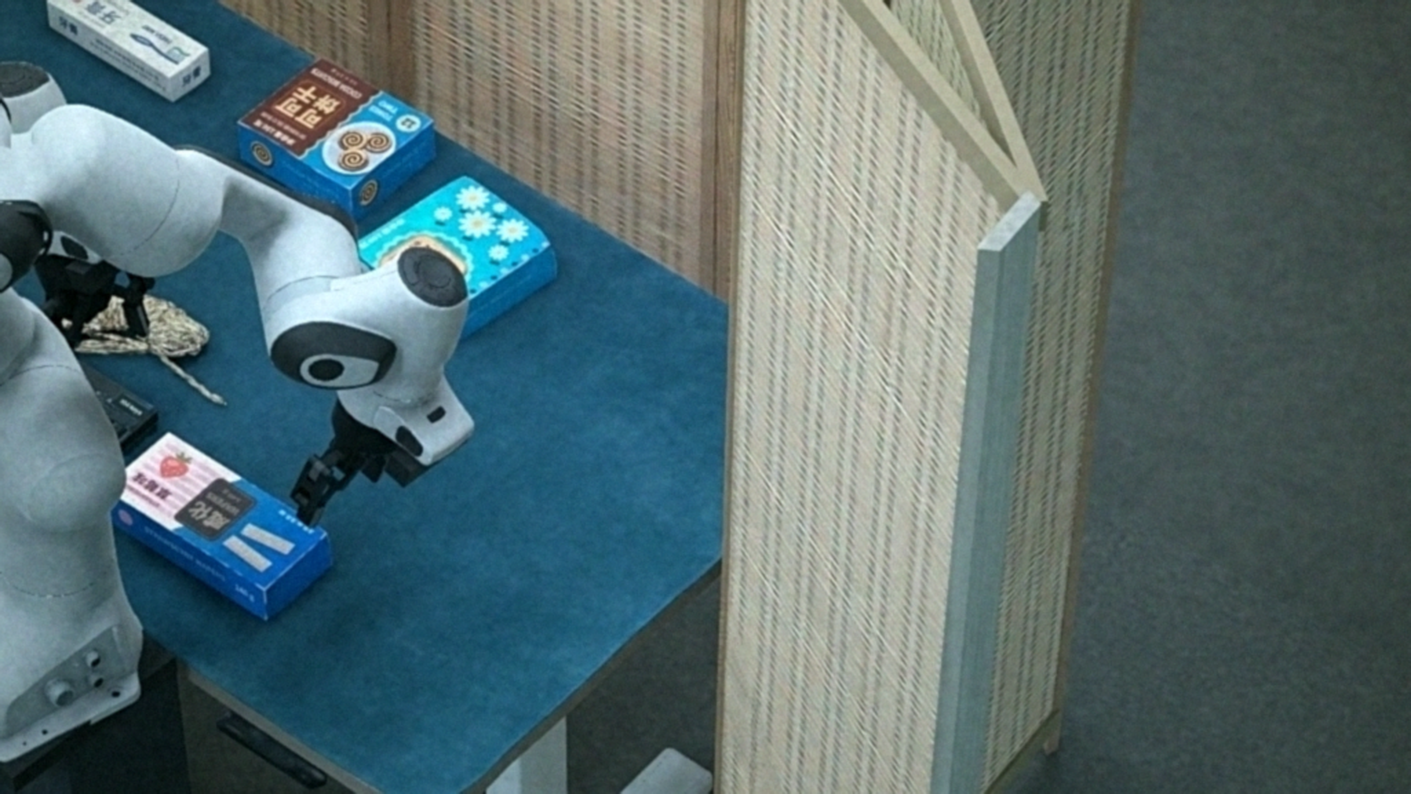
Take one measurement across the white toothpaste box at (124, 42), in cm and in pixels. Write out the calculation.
Physical span ≈ 7.0 cm
Edges: (111, 64), (144, 10)
Span in pixels = √((144 − 111)² + (64 − 10)²) = 63 px
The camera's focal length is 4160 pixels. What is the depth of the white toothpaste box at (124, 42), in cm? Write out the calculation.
Distance from the camera = focal length × physical span / span in pixels = 4160 × 7.0 / 63 = 462.2 cm
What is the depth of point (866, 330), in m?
3.446
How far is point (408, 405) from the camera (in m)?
3.787
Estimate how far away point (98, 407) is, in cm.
370.7
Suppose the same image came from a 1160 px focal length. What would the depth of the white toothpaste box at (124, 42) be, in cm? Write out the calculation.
Distance from the camera = focal length × physical span / span in pixels = 1160 × 7.0 / 63 = 128.9 cm
